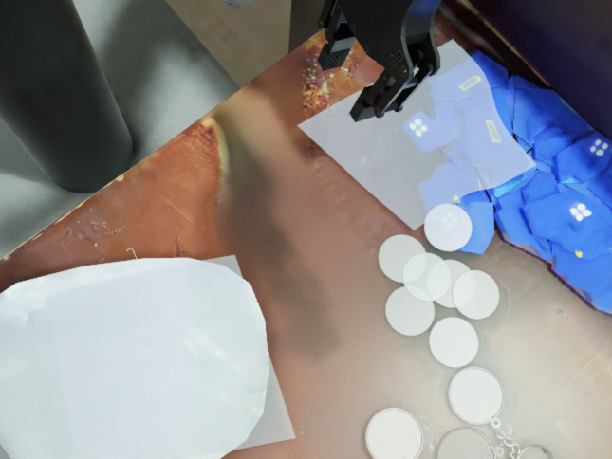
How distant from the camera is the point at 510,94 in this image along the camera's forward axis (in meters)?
0.59

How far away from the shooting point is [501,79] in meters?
0.59

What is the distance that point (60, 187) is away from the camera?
105.6 centimetres

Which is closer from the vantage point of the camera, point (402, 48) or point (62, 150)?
point (402, 48)

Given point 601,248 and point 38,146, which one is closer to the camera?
point 601,248

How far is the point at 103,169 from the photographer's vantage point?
3.297ft

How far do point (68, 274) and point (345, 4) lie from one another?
0.870ft

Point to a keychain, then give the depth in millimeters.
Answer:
(395,438), 511 millimeters

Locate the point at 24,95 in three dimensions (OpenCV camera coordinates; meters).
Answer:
(-0.285, -0.136, 0.765)

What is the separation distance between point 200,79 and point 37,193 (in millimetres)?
286

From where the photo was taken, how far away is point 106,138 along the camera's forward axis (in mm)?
949

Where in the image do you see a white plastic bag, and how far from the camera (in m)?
[8,359], 0.506 m

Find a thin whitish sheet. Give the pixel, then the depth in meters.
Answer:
(119,403), 0.499 meters

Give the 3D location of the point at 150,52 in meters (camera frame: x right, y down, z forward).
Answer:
(-0.232, -0.265, 1.124)

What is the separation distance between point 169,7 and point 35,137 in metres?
0.39

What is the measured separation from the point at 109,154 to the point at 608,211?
65.1 centimetres

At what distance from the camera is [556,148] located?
0.57 m

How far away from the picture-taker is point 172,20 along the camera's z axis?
3.745ft

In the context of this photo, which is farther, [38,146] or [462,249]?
[38,146]

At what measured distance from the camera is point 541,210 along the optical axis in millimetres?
558
